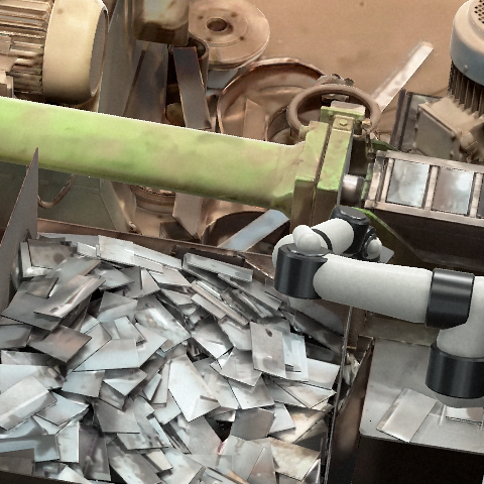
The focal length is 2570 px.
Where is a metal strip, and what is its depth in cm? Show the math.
Position in the image: (186, 62)
Edge pixels: (179, 90), (203, 86)
Size in the image = √((203 - 179)² + (90 - 86)²) = 24 px
True size ≈ 5.5 cm
Depth = focal length × true size / size in the image = 2570 × 5.5 / 24 = 589.0 cm
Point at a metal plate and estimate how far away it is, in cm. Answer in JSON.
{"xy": [250, 288], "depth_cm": 434.0}
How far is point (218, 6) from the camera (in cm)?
603.2
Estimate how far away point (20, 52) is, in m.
4.921
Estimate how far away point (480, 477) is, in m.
4.722
